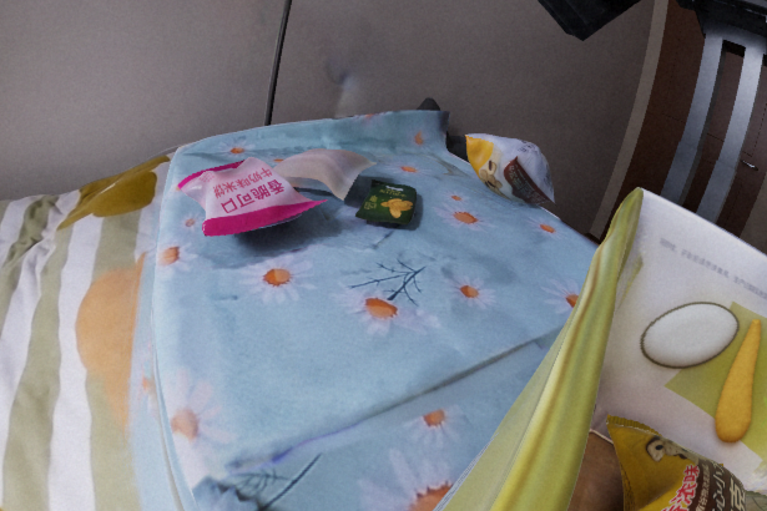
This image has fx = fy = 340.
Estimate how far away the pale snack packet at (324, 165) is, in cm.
34.0
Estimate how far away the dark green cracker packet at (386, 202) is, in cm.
33.3
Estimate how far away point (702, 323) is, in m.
0.104
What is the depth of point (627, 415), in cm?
13.0
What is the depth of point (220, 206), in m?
0.241
